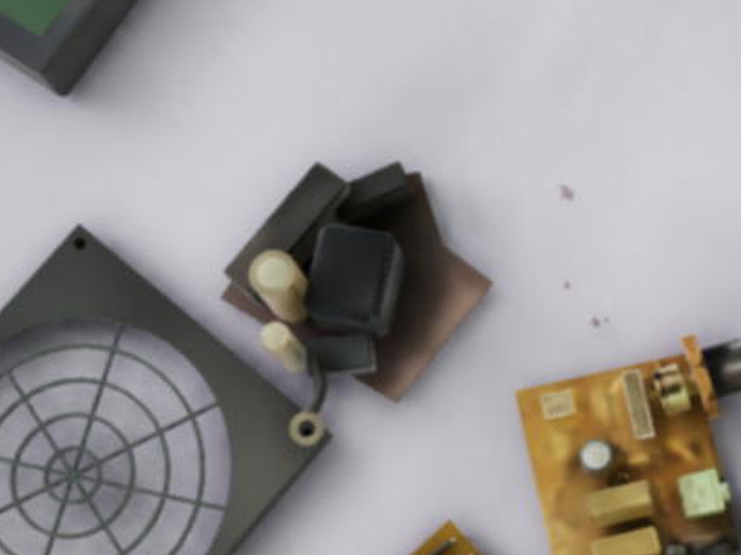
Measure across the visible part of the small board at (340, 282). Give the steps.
True size ≈ 8.2 cm
Opposite edges: (284, 198), (410, 387)
Size in pixels = √((410 − 284)² + (387 − 198)²) = 227 px
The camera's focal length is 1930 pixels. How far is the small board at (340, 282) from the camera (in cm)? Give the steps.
Depth = focal length × true size / size in pixels = 1930 × 8.2 / 227 = 69.7 cm
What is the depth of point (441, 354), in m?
0.704
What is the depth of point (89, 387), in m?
0.706
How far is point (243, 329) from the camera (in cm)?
71.0
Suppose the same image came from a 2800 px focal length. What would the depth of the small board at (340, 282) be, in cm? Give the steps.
Depth = focal length × true size / size in pixels = 2800 × 8.2 / 227 = 101.1 cm
